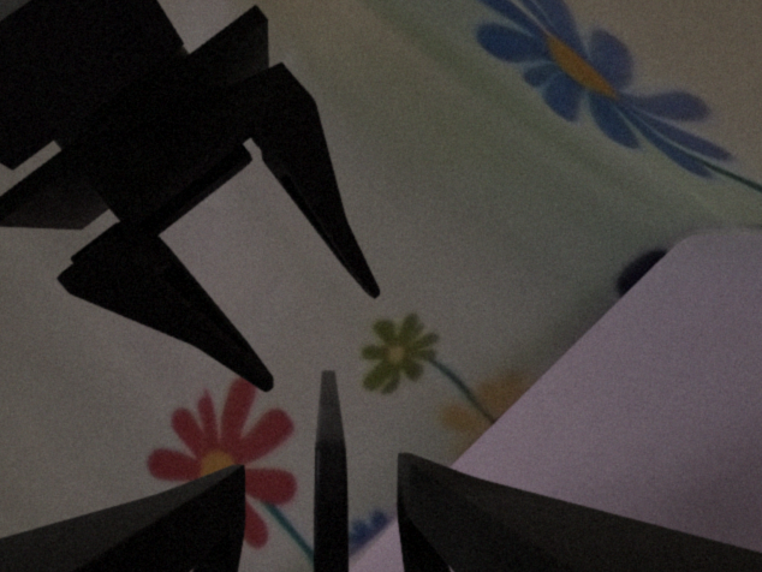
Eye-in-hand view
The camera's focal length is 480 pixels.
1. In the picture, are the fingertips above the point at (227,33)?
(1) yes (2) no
2
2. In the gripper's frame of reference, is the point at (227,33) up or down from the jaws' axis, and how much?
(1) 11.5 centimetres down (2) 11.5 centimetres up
2
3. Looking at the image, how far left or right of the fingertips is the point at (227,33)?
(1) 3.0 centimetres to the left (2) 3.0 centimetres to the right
1
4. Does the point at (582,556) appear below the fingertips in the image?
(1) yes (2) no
1
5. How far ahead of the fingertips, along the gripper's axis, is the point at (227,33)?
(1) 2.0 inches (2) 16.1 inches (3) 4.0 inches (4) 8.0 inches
1
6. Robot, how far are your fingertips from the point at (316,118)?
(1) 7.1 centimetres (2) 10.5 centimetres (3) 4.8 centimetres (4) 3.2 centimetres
2
